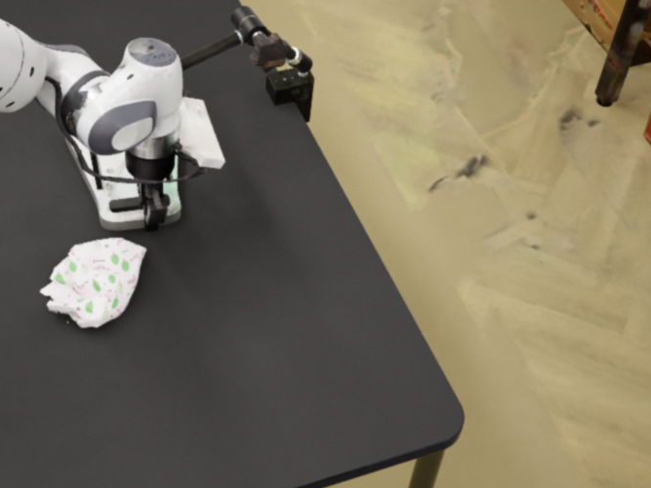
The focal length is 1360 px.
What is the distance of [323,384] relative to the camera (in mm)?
2003

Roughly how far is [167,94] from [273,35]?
258 mm

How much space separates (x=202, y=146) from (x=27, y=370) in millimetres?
413

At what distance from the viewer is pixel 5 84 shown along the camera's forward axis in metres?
1.65

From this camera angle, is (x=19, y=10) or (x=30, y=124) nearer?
(x=30, y=124)

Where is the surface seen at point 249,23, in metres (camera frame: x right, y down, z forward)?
(-0.119, -0.346, 2.142)

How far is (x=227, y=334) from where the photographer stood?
2047 millimetres

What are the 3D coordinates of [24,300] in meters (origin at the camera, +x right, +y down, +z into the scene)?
(-0.452, 0.085, 2.054)

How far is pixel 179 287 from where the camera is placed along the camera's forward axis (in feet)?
6.88

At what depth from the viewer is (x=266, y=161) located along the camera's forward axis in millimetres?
2286

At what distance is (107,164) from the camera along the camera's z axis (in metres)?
2.22

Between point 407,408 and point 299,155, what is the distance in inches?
20.73

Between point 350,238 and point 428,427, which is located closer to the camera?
point 428,427

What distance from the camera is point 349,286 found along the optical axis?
212.8cm

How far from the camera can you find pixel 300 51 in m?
2.32

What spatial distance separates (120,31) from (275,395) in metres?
0.82

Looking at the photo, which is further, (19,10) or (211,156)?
(19,10)
